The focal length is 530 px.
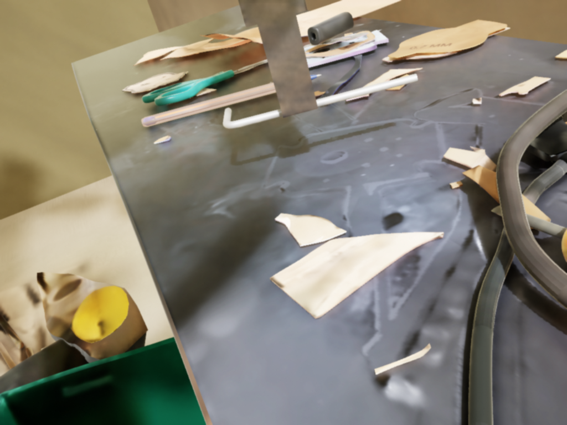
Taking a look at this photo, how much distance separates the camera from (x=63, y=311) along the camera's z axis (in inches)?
55.91

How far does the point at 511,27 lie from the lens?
0.530 meters

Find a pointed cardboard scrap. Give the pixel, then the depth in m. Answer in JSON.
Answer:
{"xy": [299, 226], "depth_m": 0.253}

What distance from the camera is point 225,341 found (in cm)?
20.2

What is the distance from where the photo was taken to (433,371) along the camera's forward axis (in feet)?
0.541

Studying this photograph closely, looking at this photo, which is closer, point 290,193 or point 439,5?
point 290,193

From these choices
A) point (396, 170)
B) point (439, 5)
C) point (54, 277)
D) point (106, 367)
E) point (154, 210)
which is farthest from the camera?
point (54, 277)

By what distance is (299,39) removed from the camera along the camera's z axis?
9.97 inches

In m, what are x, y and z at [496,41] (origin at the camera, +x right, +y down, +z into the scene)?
(0.169, -0.136, 0.419)

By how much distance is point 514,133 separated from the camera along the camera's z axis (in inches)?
8.64

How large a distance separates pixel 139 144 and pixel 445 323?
1.043 ft

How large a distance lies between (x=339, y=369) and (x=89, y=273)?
2.074m

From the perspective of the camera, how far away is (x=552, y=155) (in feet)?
0.765

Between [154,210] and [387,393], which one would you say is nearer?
[387,393]

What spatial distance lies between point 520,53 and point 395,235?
0.232 meters

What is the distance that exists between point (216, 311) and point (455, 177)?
0.436 ft

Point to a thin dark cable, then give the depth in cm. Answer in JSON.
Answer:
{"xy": [480, 391], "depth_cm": 14.7}

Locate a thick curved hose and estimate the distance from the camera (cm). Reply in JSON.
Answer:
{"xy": [524, 249], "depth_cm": 17.3}

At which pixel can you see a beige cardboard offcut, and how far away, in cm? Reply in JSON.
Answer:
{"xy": [345, 264], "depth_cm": 22.0}

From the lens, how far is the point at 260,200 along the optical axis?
293 mm

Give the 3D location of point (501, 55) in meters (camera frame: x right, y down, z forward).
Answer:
(0.160, -0.115, 0.388)
